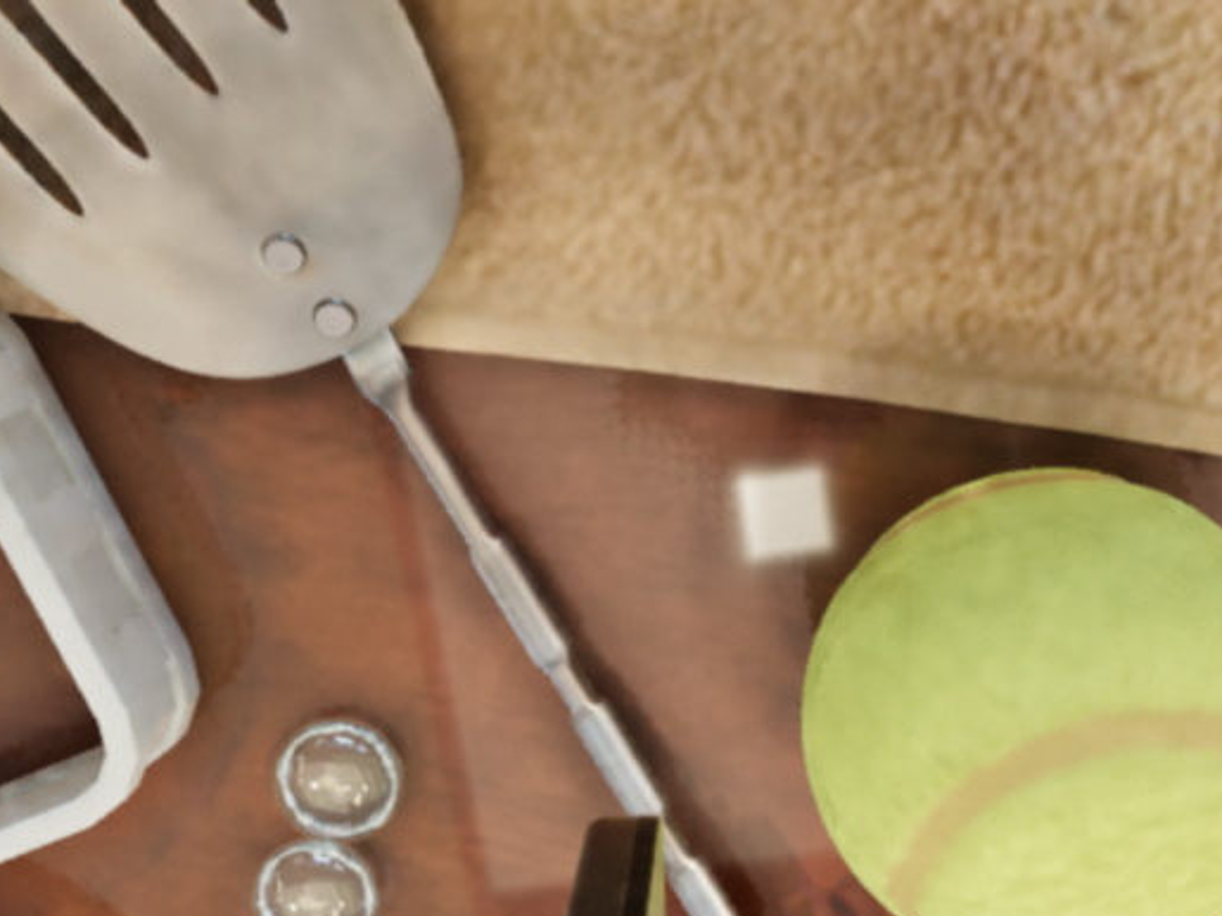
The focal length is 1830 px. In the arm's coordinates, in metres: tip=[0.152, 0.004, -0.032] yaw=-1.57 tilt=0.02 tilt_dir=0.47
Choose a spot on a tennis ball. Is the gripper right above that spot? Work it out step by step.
Tennis ball: at (1049, 765)
Going straight down, the gripper lands at: (1089, 714)
Error right in the picture ≈ -0.005 m
Error up in the picture ≈ -0.005 m
Picture right, in the arm's axes = (cos(yaw), sin(yaw)) = (cos(-1.57), sin(-1.57)) = (0.001, -1.000)
Picture up, in the arm's axes = (-sin(yaw), cos(yaw)) = (1.000, 0.001)
Move = error right * picture right + error up * picture up = -0.005 * (0.001, -1.000) + (-0.005) * (1.000, 0.001) = (-0.005, 0.005) m
Target = tip + move = (0.152, 0.004) + (-0.005, 0.005) = (0.147, 0.009) m
Length of the move = sqrt((-0.005)^2 + 0.005^2) = 0.007 m
Lined up (within 0.02 m)? 0.007 < 0.02, so yes
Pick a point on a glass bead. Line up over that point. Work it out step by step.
Glass bead: at (319, 912)
Going straight down, the gripper lands at: (1089, 714)
Error right in the picture ≈ -0.103 m
Error up in the picture ≈ -0.053 m
Picture right, in the arm's axes = (cos(yaw), sin(yaw)) = (cos(-1.57), sin(-1.57)) = (0.001, -1.000)
Picture up, in the arm's axes = (-sin(yaw), cos(yaw)) = (1.000, 0.001)
Move = error right * picture right + error up * picture up = -0.103 * (0.001, -1.000) + (-0.053) * (1.000, 0.001) = (-0.053, 0.103) m
Target = tip + move = (0.152, 0.004) + (-0.053, 0.103) = (0.099, 0.107) m
Length of the move = sqrt((-0.053)^2 + 0.103^2) = 0.116 m
Lined up before the move (within 0.02 m)? 0.116 >= 0.02, so no
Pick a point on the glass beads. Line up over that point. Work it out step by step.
Glass beads: at (326, 772)
Going straight down, the gripper lands at: (1089, 714)
Error right in the picture ≈ -0.100 m
Error up in the picture ≈ -0.030 m
Picture right, in the arm's axes = (cos(yaw), sin(yaw)) = (cos(-1.57), sin(-1.57)) = (0.001, -1.000)
Picture up, in the arm's axes = (-sin(yaw), cos(yaw)) = (1.000, 0.001)
Move = error right * picture right + error up * picture up = -0.100 * (0.001, -1.000) + (-0.030) * (1.000, 0.001) = (-0.030, 0.100) m
Target = tip + move = (0.152, 0.004) + (-0.030, 0.100) = (0.122, 0.104) m
Length of the move = sqrt((-0.030)^2 + 0.100^2) = 0.104 m
Lined up before the move (within 0.02 m)? 0.104 >= 0.02, so no
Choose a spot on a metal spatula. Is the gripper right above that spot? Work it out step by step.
Metal spatula: at (328, 226)
Going straight down, the gripper lands at: (1089, 714)
Error right in the picture ≈ -0.095 m
Error up in the picture ≈ 0.047 m
Picture right, in the arm's axes = (cos(yaw), sin(yaw)) = (cos(-1.57), sin(-1.57)) = (0.001, -1.000)
Picture up, in the arm's axes = (-sin(yaw), cos(yaw)) = (1.000, 0.001)
Move = error right * picture right + error up * picture up = -0.095 * (0.001, -1.000) + 0.047 * (1.000, 0.001) = (0.047, 0.095) m
Target = tip + move = (0.152, 0.004) + (0.047, 0.095) = (0.199, 0.099) m
Length of the move = sqrt(0.047^2 + 0.095^2) = 0.106 m
Lined up (within 0.02 m)? 0.106 >= 0.02, so no
